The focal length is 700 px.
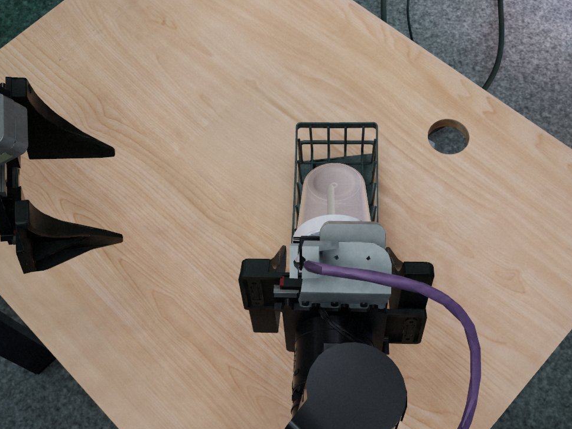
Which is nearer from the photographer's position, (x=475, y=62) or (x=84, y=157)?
(x=84, y=157)

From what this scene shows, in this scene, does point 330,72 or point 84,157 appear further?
point 330,72

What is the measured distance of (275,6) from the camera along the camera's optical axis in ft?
3.175

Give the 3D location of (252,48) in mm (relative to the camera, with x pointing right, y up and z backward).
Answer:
(-45, 225, -940)

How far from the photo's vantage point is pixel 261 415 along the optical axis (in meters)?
0.740

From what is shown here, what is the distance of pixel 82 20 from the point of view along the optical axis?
0.981m

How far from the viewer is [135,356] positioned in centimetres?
77.6

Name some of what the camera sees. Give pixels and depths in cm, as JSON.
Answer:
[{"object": "dark green wire basket", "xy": [364, 162], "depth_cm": 80.4}]

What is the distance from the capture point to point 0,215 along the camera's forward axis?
1.864 ft

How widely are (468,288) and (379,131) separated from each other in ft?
0.744

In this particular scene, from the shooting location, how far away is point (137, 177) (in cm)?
87.0

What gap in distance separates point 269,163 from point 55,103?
30.4cm

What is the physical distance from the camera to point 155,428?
74.2 centimetres

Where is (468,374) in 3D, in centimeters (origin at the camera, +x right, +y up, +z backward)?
(19.5, -17.1, -74.3)

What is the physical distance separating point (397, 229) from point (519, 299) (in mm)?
156

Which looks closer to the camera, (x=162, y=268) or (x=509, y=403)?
(x=509, y=403)

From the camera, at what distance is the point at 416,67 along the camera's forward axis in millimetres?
909

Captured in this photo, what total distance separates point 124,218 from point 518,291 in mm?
468
